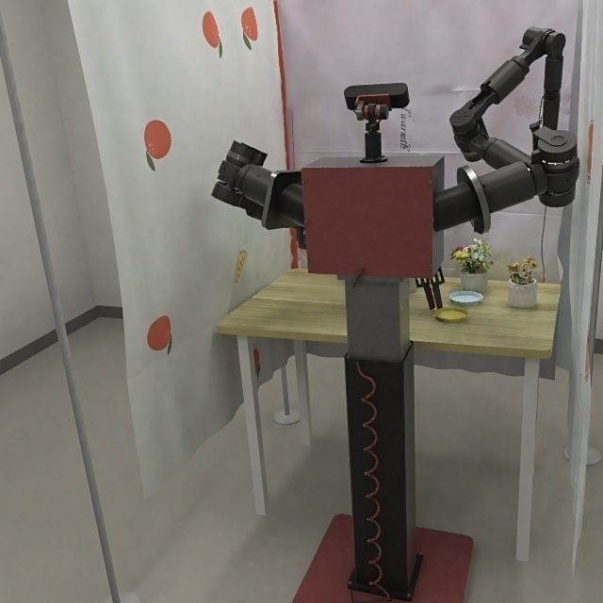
What's the range from the camera to the small white saucer @ (x=468, y=296)?

Estimated at 2.23 metres.

What's the range from the camera to pixel (x=497, y=258)?

Estimated at 2.37 metres.

What's the range from the camera to the yellow saucer @ (x=443, y=312)?

Estimated at 2.11 metres.

What's the range from the camera to the white pot @ (x=527, y=293)?

Estimated at 2.08 metres.

What's the range from the camera to pixel (x=457, y=283)?

Estimated at 2.38 metres.

